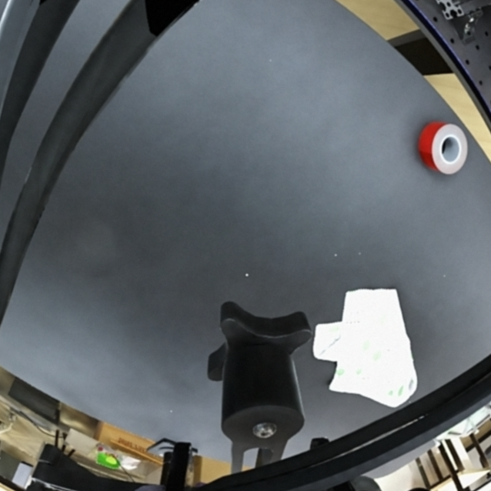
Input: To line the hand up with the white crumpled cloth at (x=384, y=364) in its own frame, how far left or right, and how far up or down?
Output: right by 206 mm; down by 89 mm
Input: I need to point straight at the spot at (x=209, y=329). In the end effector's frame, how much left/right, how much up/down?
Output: left by 31 mm; down by 26 mm
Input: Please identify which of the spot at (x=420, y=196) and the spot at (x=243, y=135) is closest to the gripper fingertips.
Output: the spot at (x=243, y=135)
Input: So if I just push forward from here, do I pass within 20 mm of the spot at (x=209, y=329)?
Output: no
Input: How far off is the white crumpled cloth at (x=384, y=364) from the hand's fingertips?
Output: 320 mm
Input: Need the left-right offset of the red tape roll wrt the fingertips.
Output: right by 223 mm
